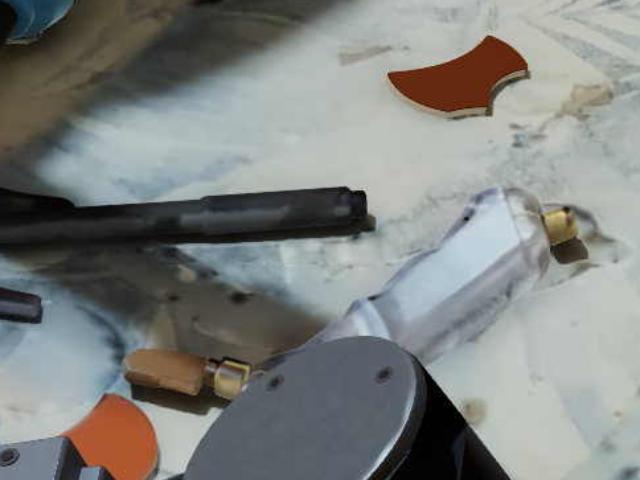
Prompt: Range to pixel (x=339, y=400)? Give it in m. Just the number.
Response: 0.76

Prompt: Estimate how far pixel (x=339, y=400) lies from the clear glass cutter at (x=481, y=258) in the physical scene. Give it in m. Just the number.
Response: 0.47

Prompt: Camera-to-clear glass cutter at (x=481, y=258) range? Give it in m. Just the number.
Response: 1.23

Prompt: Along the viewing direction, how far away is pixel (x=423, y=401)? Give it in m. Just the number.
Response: 0.75

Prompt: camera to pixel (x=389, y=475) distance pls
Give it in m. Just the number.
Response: 0.74

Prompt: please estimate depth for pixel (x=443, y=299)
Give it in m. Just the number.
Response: 1.21

